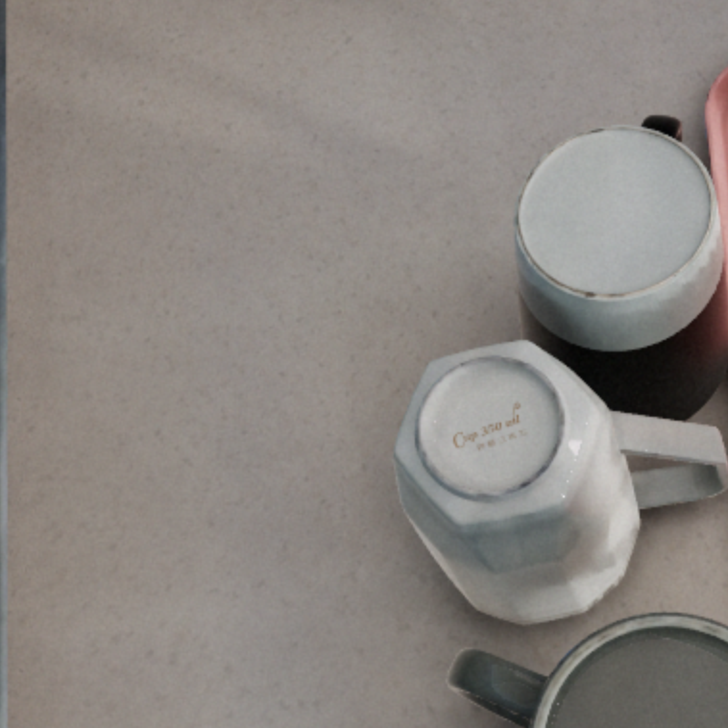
**I want the depth gap: how far behind the white mug at (471,458) is the spot at pixel (469,198)? Reply in plain English.**
The distance from the camera to the spot at pixel (469,198) minus the distance to the white mug at (471,458) comes out to 0.168 m.

**Where along the depth axis is the spot at pixel (365,41), counting from the camera? Reply in plain English.**
The depth of the spot at pixel (365,41) is 0.533 m.

**I want to know how far the spot at pixel (644,64) is from the camera. Reply in plain English.**
From the viewpoint of this photo, the spot at pixel (644,64) is 0.483 m away.

**Guess how far the spot at pixel (75,91) is from the lens. Reply in plain English.**
Relative to the camera, the spot at pixel (75,91) sits at a depth of 0.570 m.

**Work out how far the spot at pixel (387,273) is from the camera's viewpoint. Reply in plain English.**
In this image, the depth of the spot at pixel (387,273) is roughly 0.474 m.

